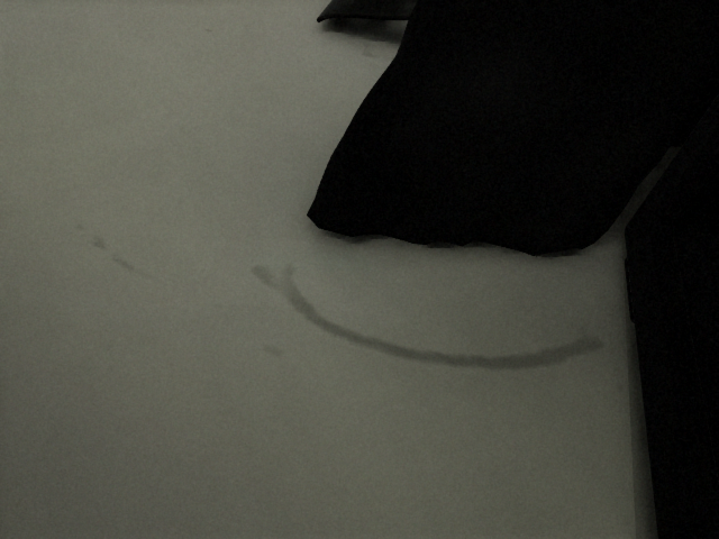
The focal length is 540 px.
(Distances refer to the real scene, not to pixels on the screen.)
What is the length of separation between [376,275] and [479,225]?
0.06m

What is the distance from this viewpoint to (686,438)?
0.590ft

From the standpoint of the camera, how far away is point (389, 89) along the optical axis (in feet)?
0.74

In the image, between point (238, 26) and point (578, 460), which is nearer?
point (578, 460)

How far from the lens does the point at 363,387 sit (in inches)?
8.73

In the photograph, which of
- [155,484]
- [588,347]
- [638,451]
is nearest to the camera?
[155,484]

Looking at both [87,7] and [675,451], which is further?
[87,7]

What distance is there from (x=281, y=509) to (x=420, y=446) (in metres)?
0.06

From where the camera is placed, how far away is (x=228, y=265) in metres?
0.25

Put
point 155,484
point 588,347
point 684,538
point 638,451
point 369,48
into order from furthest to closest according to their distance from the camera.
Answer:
point 369,48
point 588,347
point 638,451
point 155,484
point 684,538

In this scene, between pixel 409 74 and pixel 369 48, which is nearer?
pixel 409 74

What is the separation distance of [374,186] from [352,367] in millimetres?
81

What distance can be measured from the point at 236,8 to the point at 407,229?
0.25 metres

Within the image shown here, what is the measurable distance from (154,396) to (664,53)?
235mm

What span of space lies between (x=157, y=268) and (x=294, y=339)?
0.07 m

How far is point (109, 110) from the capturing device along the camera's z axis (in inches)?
12.45

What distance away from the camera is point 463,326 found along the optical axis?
0.799 ft

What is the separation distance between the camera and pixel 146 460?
198mm

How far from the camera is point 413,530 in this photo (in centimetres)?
19.0

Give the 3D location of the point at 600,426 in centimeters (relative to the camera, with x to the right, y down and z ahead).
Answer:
(9.8, 6.4, 21.9)

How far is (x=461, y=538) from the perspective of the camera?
0.623 feet

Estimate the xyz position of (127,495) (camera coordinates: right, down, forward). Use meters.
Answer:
(-0.082, 0.080, 0.190)

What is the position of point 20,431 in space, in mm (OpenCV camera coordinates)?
(-127, 61, 201)
